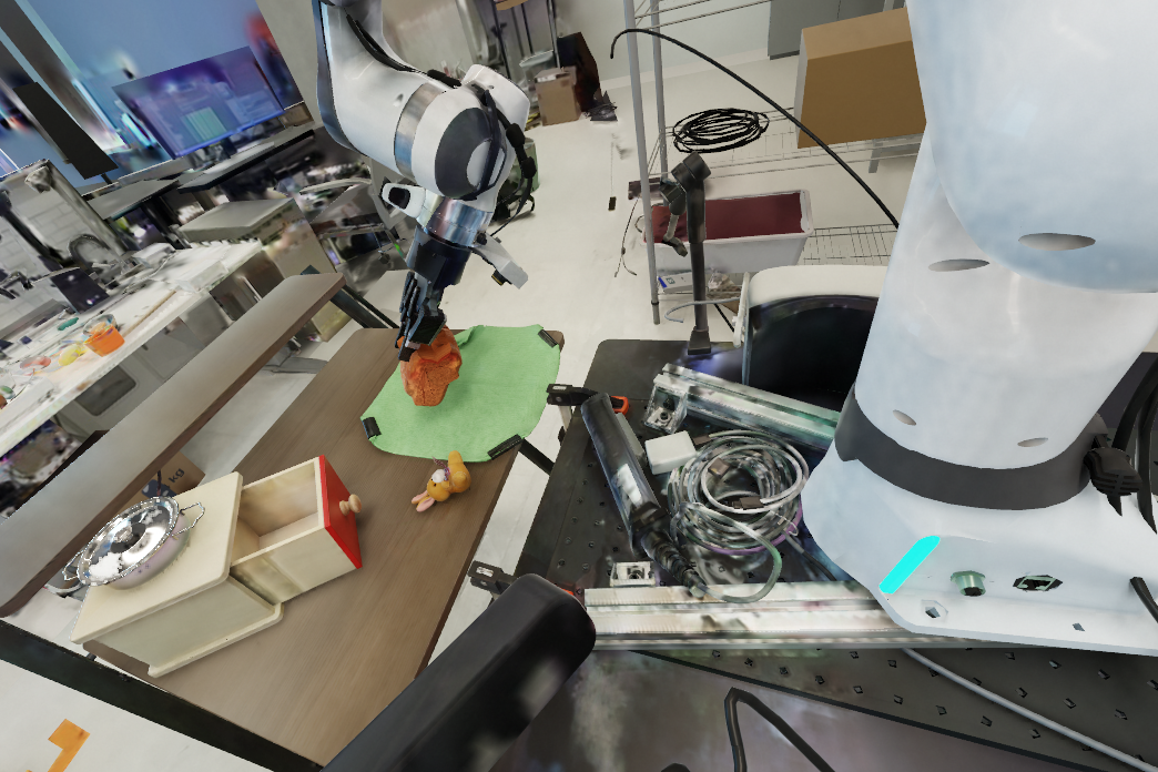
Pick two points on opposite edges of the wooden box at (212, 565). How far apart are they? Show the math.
True size ≈ 18.2 cm
Edge pixels: (180, 494), (245, 637)
Size in the image = √((245 - 180)² + (637 - 494)²) = 157 px
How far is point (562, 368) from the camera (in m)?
1.834
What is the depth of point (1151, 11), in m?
0.111
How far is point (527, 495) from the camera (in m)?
1.462
